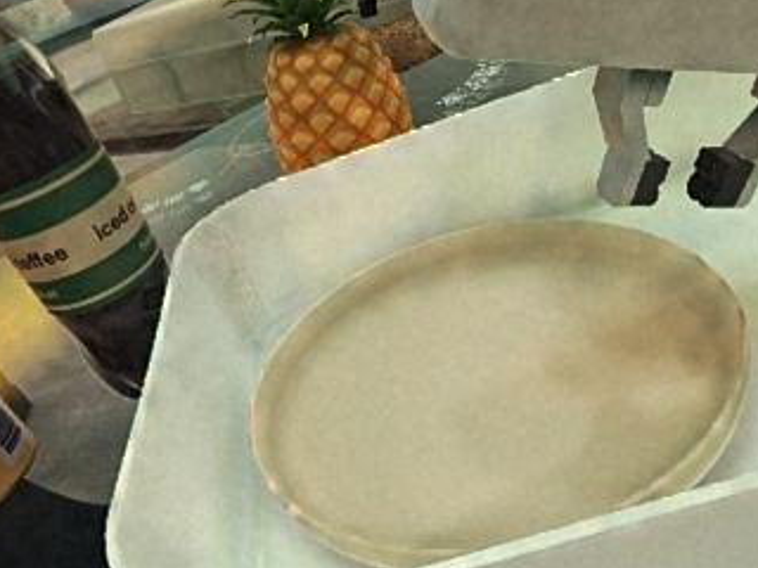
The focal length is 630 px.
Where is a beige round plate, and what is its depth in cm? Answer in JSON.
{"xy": [444, 398], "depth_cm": 26.6}
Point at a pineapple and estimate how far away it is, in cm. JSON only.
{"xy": [356, 84], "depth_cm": 36.1}
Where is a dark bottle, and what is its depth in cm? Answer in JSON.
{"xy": [48, 176], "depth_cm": 26.3}
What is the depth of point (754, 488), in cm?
12.3
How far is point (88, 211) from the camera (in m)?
0.278
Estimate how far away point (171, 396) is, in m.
0.228
